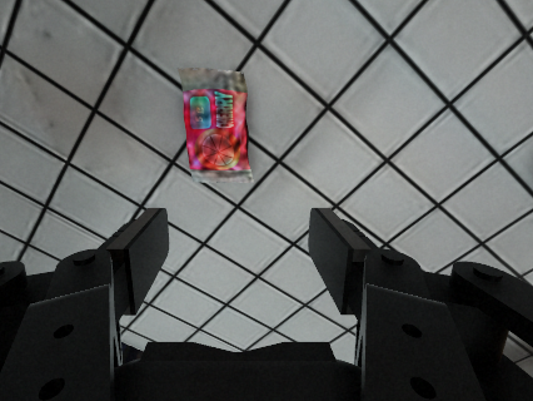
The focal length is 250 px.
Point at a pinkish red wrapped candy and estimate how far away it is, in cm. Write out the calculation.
Pixel: (220, 145)
Edges: (211, 69), (219, 181)
Size in the image = √((219 − 211)² + (181 − 69)²) = 112 px
True size ≈ 6.1 cm
Depth = focal length × true size ÷ size in the image = 250 × 6.1 ÷ 112 = 13.6 cm
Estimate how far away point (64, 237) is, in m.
0.172
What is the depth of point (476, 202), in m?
0.153
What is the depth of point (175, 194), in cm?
15.6
